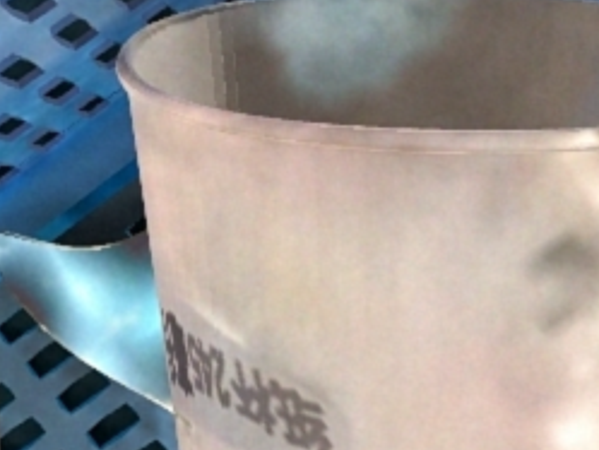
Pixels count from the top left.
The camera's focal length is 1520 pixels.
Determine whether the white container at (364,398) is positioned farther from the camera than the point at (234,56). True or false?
false
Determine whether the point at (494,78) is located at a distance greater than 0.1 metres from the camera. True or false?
true
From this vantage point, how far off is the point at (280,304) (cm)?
~14.9 centimetres
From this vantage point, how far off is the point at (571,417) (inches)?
~5.9 inches
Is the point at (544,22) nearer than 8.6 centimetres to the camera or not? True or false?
false
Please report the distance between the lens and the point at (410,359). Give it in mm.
~146 millimetres
